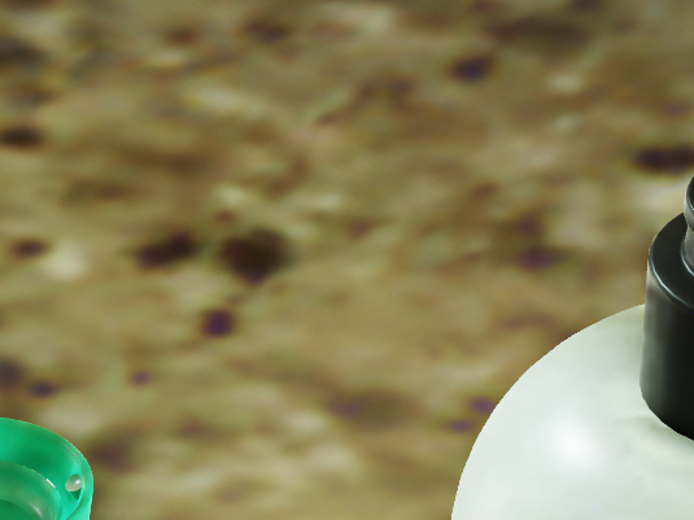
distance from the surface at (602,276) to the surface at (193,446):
75 mm.
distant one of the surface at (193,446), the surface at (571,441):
The surface at (193,446).
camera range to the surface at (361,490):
923 mm.
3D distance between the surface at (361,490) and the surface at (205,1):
131 mm.
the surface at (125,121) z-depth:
1000 mm.
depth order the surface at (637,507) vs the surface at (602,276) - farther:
The surface at (602,276).
